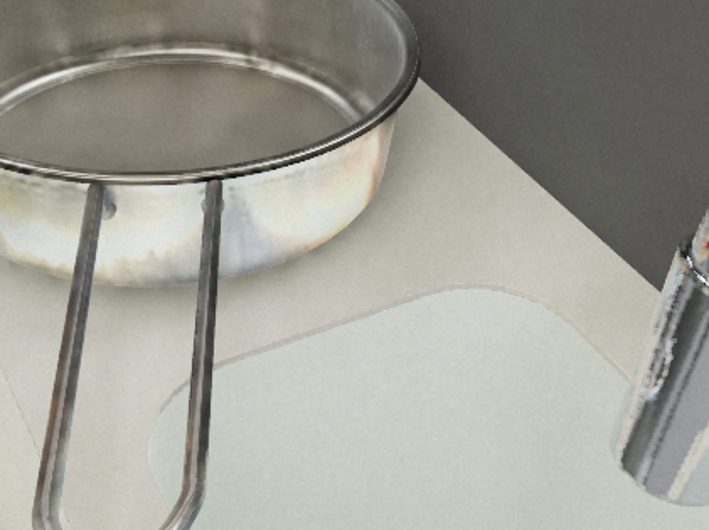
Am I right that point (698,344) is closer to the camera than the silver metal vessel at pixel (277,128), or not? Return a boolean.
true
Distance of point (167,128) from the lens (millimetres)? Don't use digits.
two hundred forty-nine millimetres
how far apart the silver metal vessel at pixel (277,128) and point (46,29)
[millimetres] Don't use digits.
fifty-five millimetres
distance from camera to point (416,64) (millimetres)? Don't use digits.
two hundred eighteen millimetres
